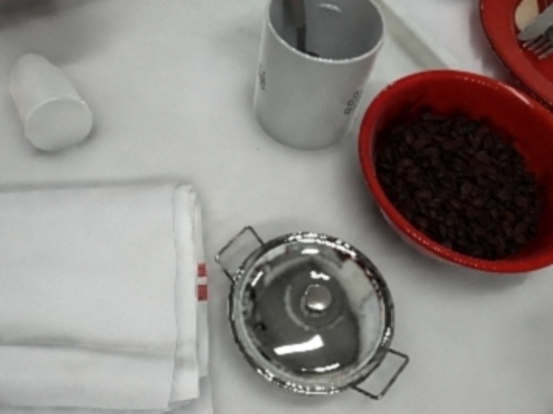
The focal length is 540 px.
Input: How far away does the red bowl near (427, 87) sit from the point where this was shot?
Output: 40.2 centimetres.
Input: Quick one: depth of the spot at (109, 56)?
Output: 44.0 centimetres.
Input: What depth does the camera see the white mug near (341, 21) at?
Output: 39.8 centimetres.
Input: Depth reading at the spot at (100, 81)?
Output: 42.6 centimetres.
